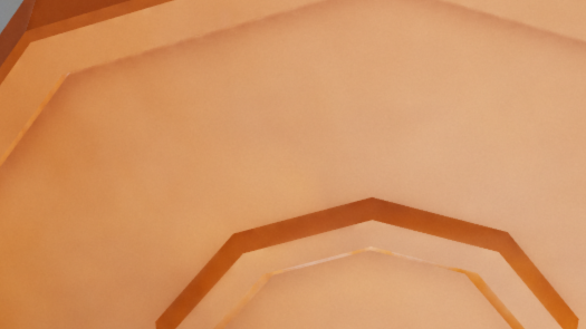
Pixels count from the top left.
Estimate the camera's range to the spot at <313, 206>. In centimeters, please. approximately 8.0 cm
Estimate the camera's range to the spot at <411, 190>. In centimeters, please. approximately 7.9 cm
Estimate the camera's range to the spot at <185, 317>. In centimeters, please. approximately 8.3 cm
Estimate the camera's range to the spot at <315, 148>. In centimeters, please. approximately 7.7 cm
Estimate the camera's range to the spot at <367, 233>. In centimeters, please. approximately 8.0 cm
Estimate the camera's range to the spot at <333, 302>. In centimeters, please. approximately 8.4 cm
